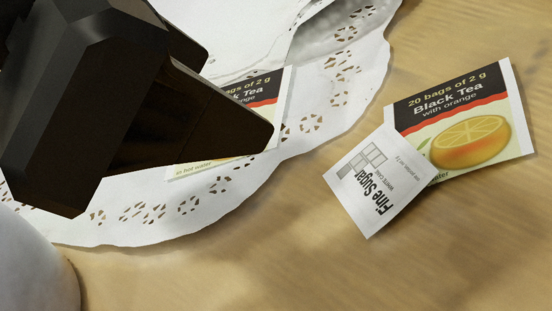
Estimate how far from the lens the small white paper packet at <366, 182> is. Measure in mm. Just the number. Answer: 520
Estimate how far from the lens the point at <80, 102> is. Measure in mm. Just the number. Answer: 361
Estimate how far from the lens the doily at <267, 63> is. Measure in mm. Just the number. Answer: 630
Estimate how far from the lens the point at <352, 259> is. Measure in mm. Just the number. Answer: 500
